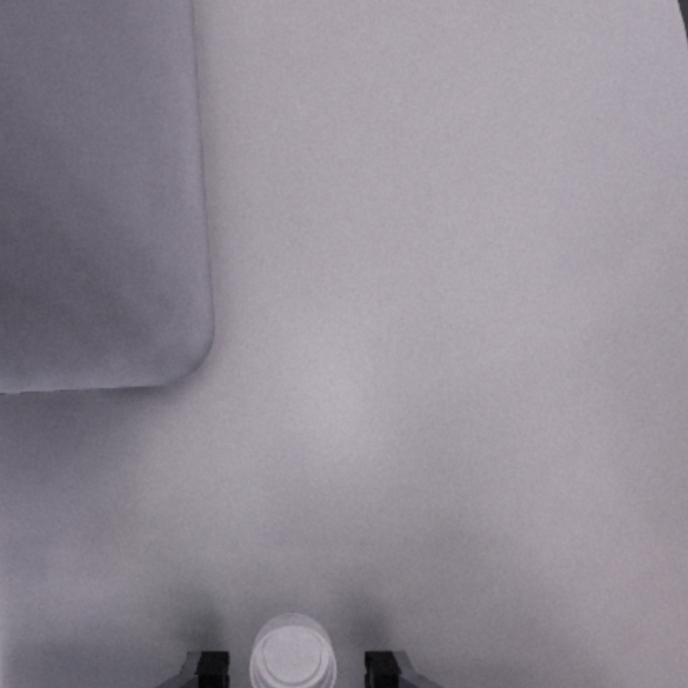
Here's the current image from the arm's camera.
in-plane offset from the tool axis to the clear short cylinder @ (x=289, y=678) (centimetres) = 0.3 left and 0.9 down
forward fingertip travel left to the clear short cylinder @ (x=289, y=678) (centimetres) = 0.8
